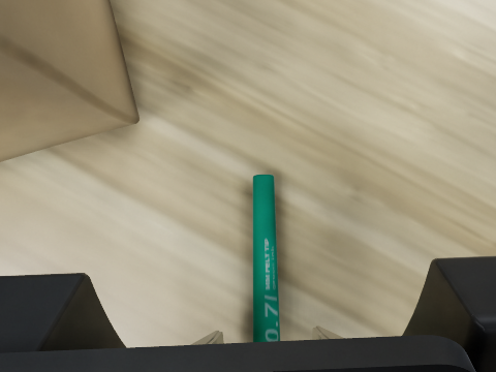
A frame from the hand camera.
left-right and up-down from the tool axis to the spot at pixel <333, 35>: 30 millimeters right, then 91 millimeters up.
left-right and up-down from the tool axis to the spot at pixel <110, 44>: 60 millimeters left, then 91 millimeters up.
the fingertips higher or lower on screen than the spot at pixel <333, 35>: Lower.
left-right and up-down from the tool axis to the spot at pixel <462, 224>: 80 millimeters right, then 24 millimeters up.
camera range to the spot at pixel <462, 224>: 173 millimeters.
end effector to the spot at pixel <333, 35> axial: 79 millimeters.
